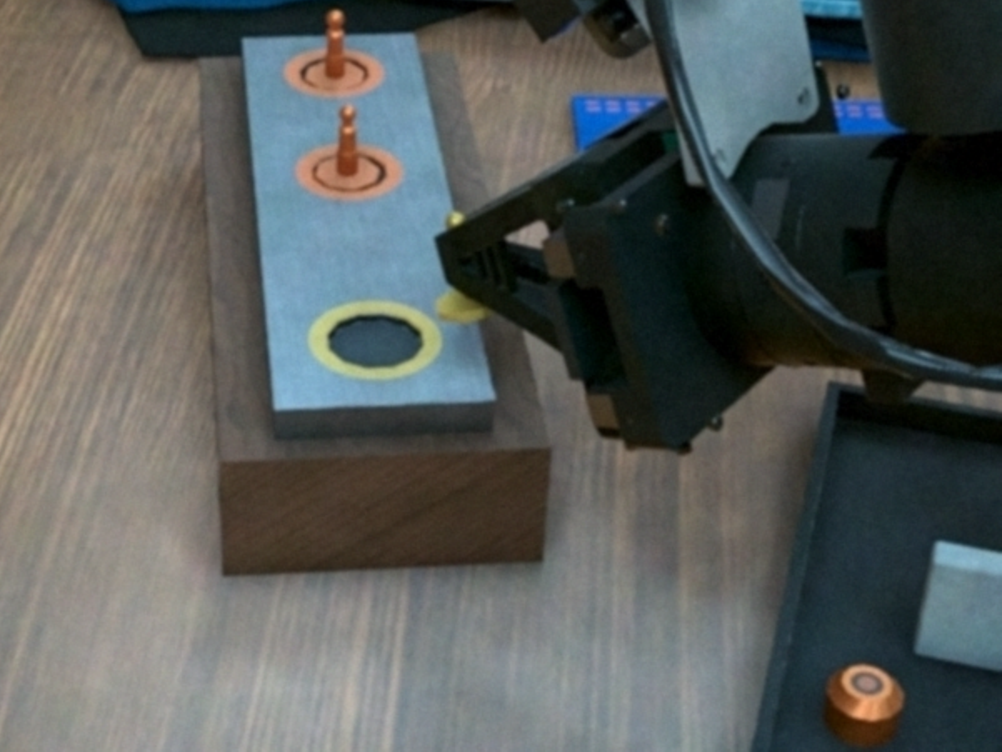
I'd like to know the width of the cap. Use m. -> Approximately 0.020 m.
Which is nearer in depth, the cap or the orange ball-tipped peg at [334, 170]? -> The cap is nearer the lens.
